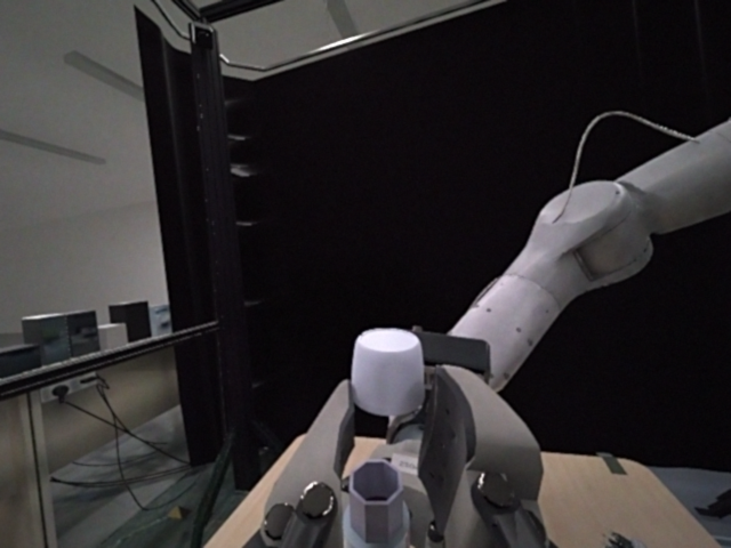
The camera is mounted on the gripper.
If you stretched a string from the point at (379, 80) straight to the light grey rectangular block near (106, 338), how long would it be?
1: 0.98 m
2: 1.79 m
2
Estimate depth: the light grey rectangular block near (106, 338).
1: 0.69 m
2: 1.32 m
2
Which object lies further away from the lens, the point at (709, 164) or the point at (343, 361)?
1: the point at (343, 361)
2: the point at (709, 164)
1
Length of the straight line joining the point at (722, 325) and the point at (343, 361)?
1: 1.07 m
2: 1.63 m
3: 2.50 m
2
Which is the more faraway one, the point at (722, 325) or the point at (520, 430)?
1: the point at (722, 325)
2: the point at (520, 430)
1
